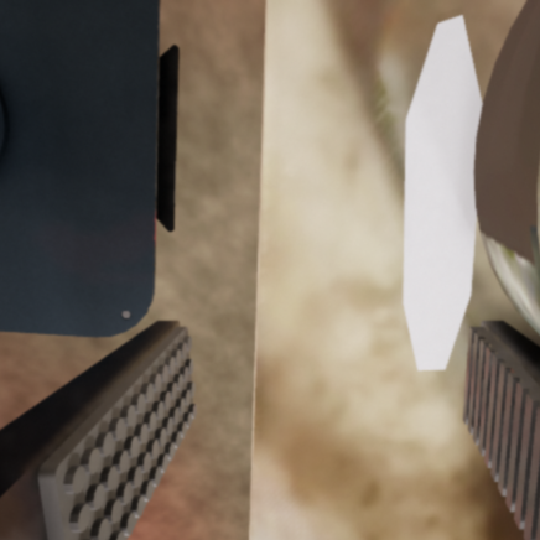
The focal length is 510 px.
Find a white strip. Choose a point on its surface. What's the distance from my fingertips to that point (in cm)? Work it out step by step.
Where the fingertips would meet: pixel (330, 367), depth ≈ 11.5 cm
White strip: pixel (435, 216), depth ≈ 13.5 cm
Ahead = object depth - fingertip depth = 13.5 - 11.5 = 2.0 cm
Right of the fingertips ≈ 2.8 cm
Down from the fingertips ≈ -3.7 cm
Total distance = √(ahead² + right² + down²) = √(2.0² + 2.8² + (-3.7)²) = 5.1 cm
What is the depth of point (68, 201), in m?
0.641
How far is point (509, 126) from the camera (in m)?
0.105
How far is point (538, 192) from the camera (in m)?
0.093
